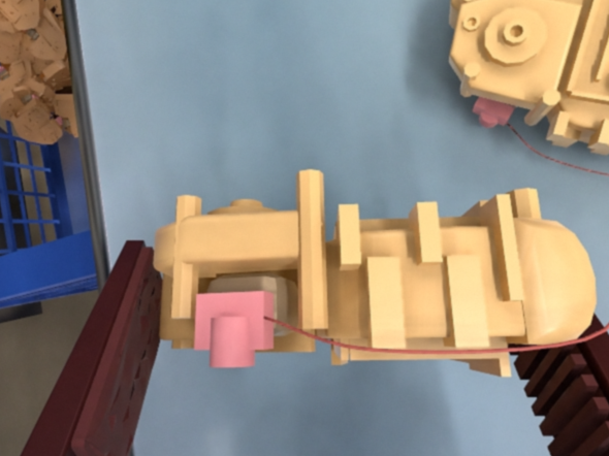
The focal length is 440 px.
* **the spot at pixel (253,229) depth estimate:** 8 cm
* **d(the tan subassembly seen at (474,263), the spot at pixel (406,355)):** 2 cm
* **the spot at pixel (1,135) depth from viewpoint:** 81 cm
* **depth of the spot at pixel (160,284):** 10 cm
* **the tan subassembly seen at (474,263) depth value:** 7 cm
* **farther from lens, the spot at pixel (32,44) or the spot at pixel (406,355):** the spot at pixel (32,44)
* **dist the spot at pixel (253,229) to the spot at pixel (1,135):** 93 cm
